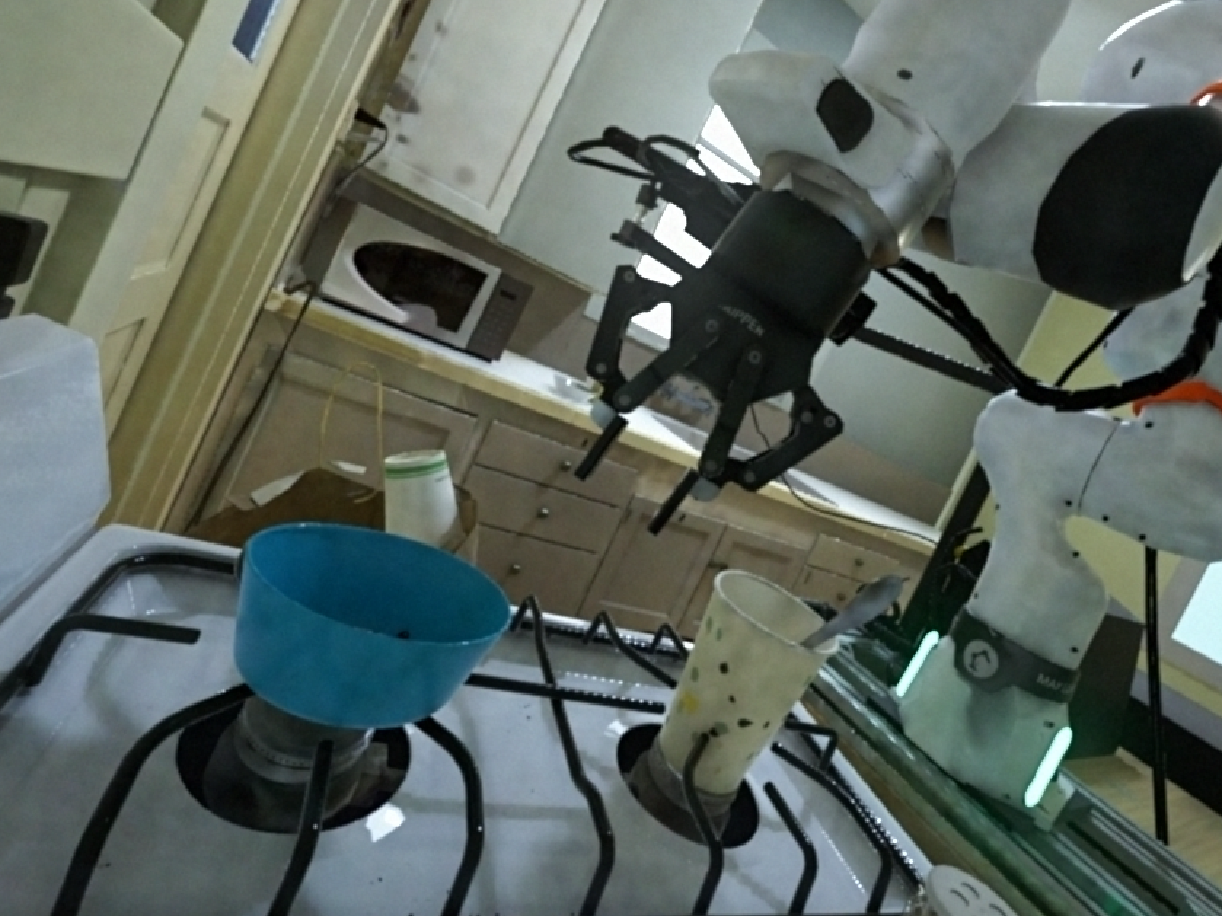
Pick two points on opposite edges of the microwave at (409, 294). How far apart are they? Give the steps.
True span ≈ 25.1 cm
Opposite edges: (394, 327), (436, 238)
Apparent span = √((436 - 394)² + (327 - 238)²) = 98 px
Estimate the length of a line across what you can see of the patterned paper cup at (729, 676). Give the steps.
True span ≈ 13.1 cm
Opposite edges: (668, 760), (790, 595)
Apparent span = √((790 - 668)² + (760 - 595)²) = 205 px
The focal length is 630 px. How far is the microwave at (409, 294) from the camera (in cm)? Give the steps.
Depth = focal length × true span / apparent span = 630 × 25.1 / 98 = 161.4 cm
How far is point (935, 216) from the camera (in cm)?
36.7
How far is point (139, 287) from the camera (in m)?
0.99
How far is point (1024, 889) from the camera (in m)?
0.52
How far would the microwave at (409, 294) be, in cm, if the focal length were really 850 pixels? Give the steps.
Depth = focal length × true span / apparent span = 850 × 25.1 / 98 = 217.7 cm
